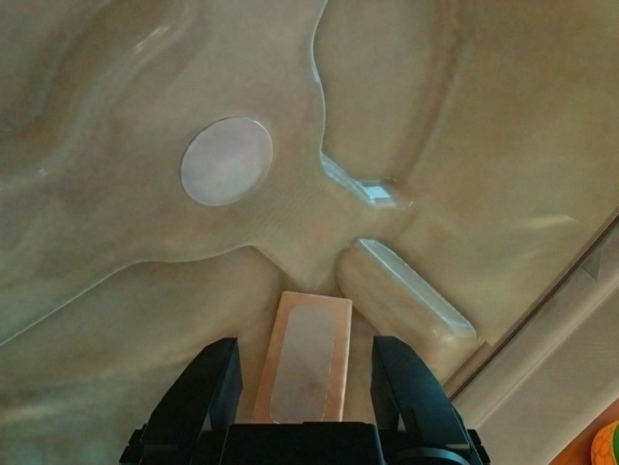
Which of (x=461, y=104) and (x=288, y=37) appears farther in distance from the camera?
(x=461, y=104)

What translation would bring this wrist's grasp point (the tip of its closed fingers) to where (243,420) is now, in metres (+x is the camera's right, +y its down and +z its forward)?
(-0.027, 0.032, 0.018)

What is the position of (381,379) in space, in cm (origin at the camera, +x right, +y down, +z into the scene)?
(2.3, 4.8, 12.3)

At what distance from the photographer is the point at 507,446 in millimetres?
159

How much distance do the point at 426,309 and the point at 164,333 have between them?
0.110 metres

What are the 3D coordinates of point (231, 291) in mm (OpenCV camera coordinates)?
(-35, 27, 169)

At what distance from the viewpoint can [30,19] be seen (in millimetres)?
75

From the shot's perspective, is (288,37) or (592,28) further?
(592,28)

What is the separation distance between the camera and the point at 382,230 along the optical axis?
0.188 metres

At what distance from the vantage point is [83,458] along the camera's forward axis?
0.425ft

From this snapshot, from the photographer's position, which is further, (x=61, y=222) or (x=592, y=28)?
(x=592, y=28)

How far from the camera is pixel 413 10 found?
13.5cm

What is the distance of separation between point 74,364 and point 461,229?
0.167m

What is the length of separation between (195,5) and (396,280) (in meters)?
0.126

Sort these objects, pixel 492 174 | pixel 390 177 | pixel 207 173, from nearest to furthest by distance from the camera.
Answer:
pixel 207 173
pixel 492 174
pixel 390 177

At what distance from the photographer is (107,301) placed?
12.9cm

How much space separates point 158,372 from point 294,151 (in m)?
0.116

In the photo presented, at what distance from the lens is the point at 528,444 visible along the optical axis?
0.515ft

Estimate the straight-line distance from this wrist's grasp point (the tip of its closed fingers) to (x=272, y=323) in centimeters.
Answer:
5.3

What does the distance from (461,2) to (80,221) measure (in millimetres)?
148

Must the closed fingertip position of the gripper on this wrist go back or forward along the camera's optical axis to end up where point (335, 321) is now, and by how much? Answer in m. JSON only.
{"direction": "forward", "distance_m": 0.020}

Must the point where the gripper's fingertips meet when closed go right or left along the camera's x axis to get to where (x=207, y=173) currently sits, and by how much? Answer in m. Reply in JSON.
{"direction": "left", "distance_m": 0.027}

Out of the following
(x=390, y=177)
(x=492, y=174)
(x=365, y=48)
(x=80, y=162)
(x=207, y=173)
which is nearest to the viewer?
(x=80, y=162)

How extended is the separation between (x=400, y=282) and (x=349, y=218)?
36 millimetres

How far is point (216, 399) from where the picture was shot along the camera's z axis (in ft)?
0.355

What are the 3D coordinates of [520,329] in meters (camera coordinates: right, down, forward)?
(0.091, 0.042, 0.162)

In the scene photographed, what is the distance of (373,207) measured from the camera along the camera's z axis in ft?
0.564
